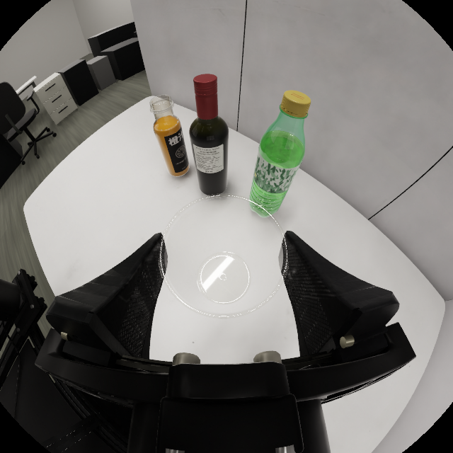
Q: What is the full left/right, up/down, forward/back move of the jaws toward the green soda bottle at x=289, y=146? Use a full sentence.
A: You'd move 7.8 cm to the right, 4.1 cm up and 12.6 cm forward.
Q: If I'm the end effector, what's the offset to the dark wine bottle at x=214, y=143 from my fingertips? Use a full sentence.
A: The move is 1.0 cm to the left, 3.4 cm up and 19.1 cm forward.
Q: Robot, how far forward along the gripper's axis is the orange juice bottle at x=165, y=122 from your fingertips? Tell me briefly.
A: 24.2 cm.
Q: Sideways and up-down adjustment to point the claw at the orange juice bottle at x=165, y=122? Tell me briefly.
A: Shift it 9.4 cm to the left and 6.9 cm up.
